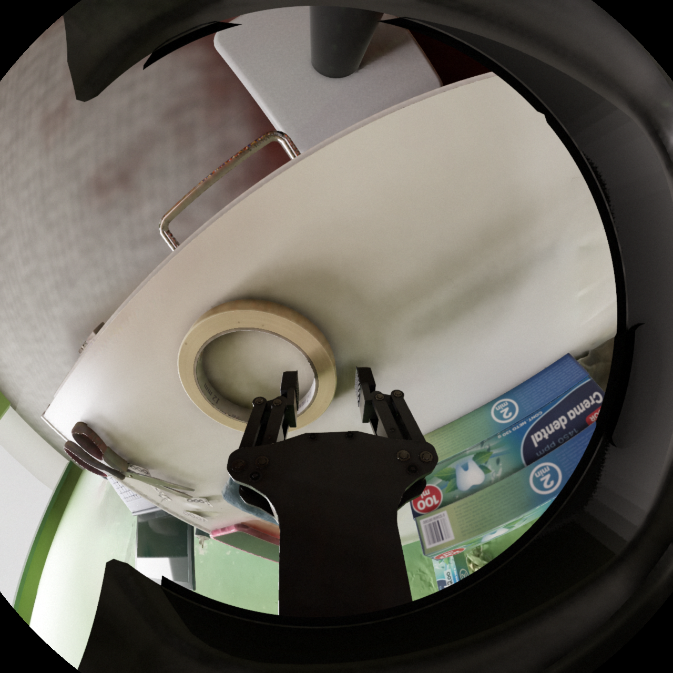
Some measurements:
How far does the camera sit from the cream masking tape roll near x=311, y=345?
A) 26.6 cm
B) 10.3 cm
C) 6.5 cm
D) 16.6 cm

D

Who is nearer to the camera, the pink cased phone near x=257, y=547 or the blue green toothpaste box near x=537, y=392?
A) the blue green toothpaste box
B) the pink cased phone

A

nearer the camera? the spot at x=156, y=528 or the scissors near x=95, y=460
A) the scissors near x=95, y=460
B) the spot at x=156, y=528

A

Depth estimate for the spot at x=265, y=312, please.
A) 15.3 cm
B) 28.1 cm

A

